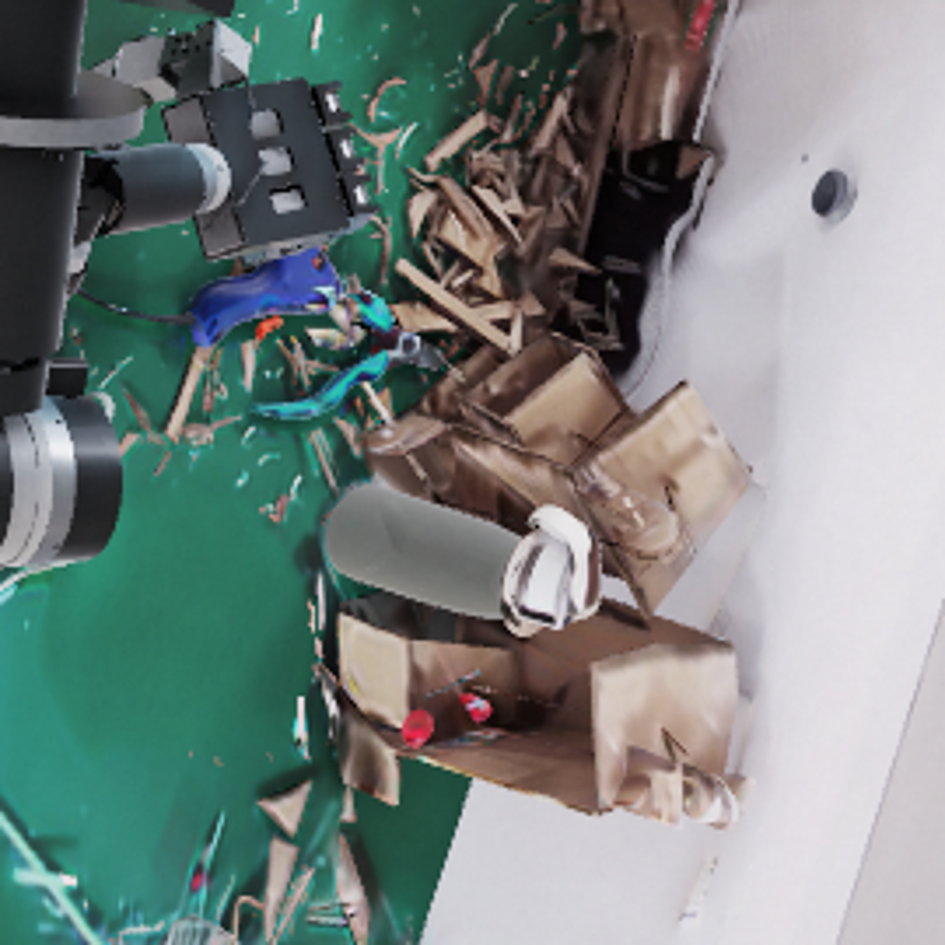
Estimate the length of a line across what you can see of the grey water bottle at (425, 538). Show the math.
Actual size: about 6.6 cm
Edges: (406, 598), (437, 504)
Size in the image = sqrt((437 - 406)^2 + (598 - 504)^2) = 99 px
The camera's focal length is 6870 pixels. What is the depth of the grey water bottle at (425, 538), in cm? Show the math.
Depth = focal length * actual size / size in the image = 6870 * 6.6 / 99 = 458.0 cm
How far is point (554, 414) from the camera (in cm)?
462.6
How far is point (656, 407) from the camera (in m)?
4.51
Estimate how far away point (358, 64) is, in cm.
463.0
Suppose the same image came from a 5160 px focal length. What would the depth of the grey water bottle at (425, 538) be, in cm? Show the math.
Depth = focal length * actual size / size in the image = 5160 * 6.6 / 99 = 344.0 cm
